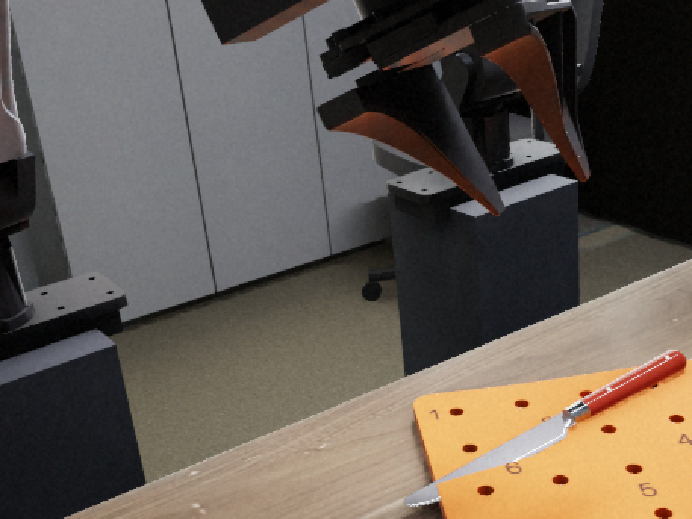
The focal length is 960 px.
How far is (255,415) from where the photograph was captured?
7.503 feet

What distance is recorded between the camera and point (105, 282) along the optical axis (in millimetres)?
796

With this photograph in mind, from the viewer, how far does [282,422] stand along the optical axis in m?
2.242

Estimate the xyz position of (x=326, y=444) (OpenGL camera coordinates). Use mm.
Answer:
(-12, -109, -571)

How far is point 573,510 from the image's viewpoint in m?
0.472

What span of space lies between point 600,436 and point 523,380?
92 mm

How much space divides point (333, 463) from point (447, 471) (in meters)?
0.072

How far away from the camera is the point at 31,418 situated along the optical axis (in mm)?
711

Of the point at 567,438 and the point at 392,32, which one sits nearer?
the point at 392,32

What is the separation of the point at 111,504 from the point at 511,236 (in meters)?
0.525

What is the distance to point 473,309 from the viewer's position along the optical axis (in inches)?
37.67

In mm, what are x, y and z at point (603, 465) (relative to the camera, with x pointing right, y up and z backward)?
(136, -109, -505)

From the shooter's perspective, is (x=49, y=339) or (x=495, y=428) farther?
(x=49, y=339)

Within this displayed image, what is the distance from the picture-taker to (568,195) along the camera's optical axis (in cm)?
97.7

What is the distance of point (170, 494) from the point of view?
54.1cm

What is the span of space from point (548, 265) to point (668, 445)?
1.588 feet

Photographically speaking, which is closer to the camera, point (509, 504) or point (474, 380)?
point (509, 504)
